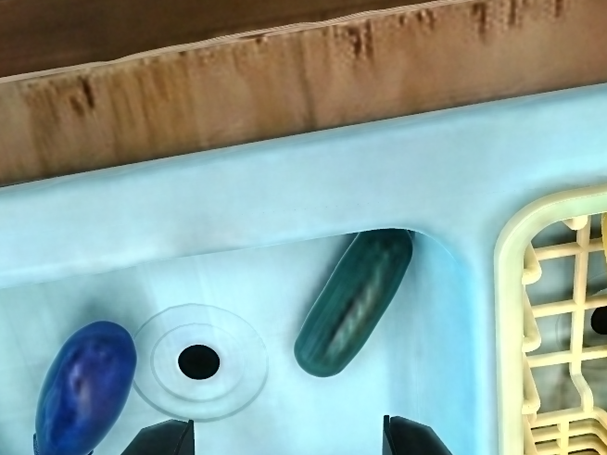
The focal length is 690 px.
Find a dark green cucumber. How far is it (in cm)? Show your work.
Position in the image: (322, 333)
Opposite edges: (327, 283), (381, 315)
Span in pixels = sqrt((381 - 327)^2 + (315 - 283)^2) = 63 px
True span: about 2.4 cm
Distance from the camera = focal length * true span / span in pixels = 690 * 2.4 / 63 = 26.3 cm
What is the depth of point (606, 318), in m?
0.319
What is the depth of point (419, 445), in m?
0.172
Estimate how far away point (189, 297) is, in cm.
27.4
